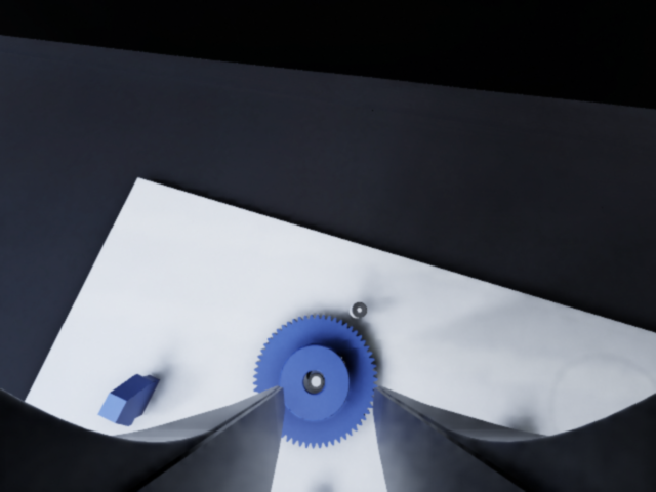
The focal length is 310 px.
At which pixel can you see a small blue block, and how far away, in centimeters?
[139,395], 14.5 centimeters

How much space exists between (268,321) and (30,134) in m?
0.21

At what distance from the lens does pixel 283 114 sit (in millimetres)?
210

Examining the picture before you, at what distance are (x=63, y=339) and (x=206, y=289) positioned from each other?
8.1cm

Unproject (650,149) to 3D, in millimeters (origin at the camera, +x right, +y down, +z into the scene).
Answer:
(214, -64, 203)

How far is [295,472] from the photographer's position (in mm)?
152

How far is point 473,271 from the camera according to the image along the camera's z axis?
183mm

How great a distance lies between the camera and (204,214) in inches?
7.28

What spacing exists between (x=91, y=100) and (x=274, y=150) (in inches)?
5.31

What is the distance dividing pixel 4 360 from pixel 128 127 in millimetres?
157

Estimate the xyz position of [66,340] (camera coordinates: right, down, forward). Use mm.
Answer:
(-144, 52, 168)

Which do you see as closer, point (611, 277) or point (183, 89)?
point (611, 277)

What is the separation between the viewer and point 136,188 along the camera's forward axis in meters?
0.19

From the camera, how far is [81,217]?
0.19 metres

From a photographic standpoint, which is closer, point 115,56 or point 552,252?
point 552,252

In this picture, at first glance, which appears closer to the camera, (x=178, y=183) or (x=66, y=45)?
(x=178, y=183)

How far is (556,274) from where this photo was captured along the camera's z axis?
0.599 ft

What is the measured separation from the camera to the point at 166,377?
16.3cm
